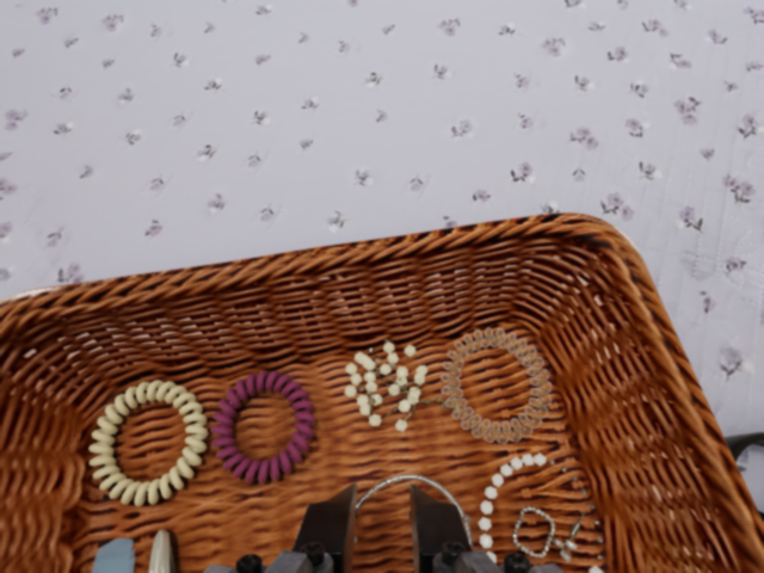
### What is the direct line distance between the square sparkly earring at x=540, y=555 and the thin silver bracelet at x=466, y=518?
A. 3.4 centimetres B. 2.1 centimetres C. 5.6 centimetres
A

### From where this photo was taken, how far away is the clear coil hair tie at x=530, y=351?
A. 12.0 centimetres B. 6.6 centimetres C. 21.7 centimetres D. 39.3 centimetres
C

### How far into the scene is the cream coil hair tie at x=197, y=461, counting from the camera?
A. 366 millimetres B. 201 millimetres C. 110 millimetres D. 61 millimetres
B

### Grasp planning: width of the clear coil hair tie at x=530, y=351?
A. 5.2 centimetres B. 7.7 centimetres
A

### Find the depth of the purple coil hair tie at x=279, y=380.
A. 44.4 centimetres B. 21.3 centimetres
B

